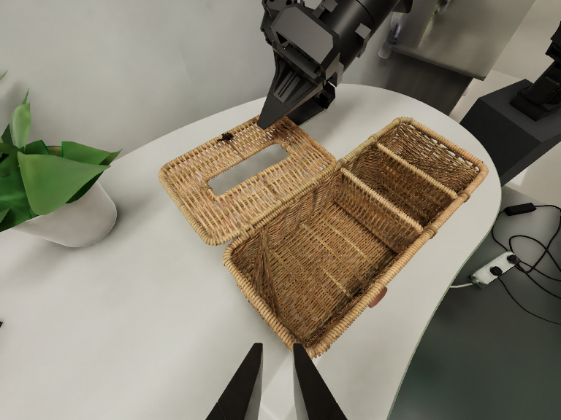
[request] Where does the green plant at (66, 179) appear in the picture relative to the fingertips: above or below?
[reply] above
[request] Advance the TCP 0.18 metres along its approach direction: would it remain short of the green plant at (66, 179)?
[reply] nope
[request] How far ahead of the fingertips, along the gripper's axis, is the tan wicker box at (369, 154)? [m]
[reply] 0.249
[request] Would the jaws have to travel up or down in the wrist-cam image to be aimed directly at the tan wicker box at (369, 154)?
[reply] up
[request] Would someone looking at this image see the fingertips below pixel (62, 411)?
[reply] nope
